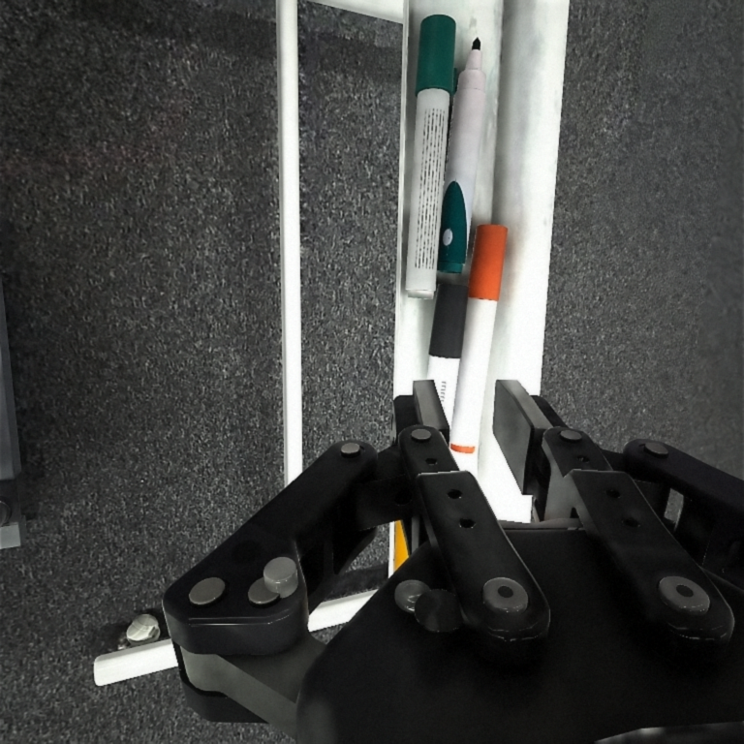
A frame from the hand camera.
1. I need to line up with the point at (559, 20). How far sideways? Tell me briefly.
Something like 7 cm to the right.
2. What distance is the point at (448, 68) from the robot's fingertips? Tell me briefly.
About 18 cm straight-line.
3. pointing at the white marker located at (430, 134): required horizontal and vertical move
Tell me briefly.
Approximately 0 cm to the left and 10 cm up.
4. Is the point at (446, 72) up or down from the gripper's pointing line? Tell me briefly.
It's up.
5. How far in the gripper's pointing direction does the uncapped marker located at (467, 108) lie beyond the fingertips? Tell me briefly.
It's 14 cm.
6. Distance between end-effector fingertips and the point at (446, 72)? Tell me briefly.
It's 18 cm.
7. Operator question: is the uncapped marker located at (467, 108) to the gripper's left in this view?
Nope
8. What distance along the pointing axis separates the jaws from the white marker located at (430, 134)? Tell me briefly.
Estimated 12 cm.
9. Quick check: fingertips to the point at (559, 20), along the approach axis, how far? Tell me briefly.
16 cm from the fingertips.
